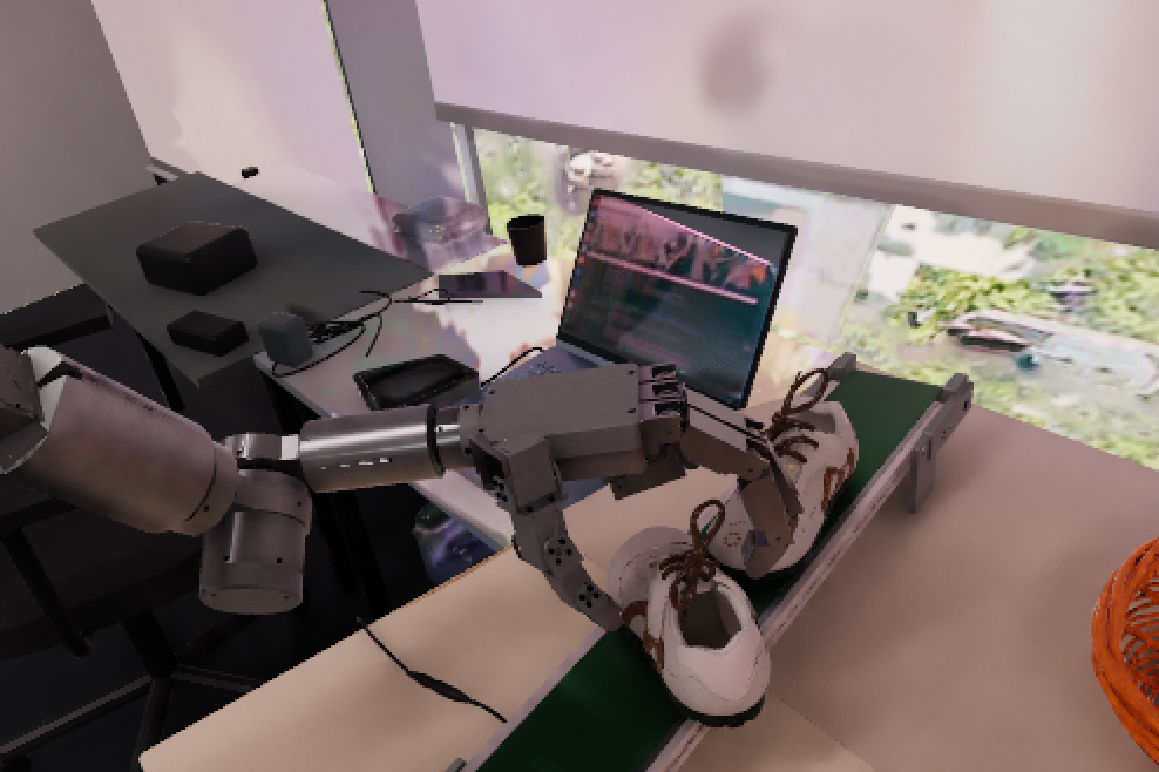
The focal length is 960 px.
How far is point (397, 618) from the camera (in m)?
0.834
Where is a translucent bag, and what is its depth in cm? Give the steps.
Location: (444, 214)
Opposite edges: (403, 236), (475, 204)
Span in the image = sqrt((475 - 403)^2 + (236 - 204)^2) = 79 px
Actual span ≈ 16.1 cm
Depth = focal length * actual span / span in the image = 960 * 16.1 / 79 = 195.6 cm
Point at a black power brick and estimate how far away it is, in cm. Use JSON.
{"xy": [202, 327], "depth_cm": 166.4}
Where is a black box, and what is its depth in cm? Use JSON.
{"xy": [191, 256], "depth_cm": 184.9}
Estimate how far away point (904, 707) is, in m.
0.660
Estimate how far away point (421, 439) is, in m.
0.620
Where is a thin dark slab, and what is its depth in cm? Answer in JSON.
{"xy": [500, 285], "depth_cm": 164.8}
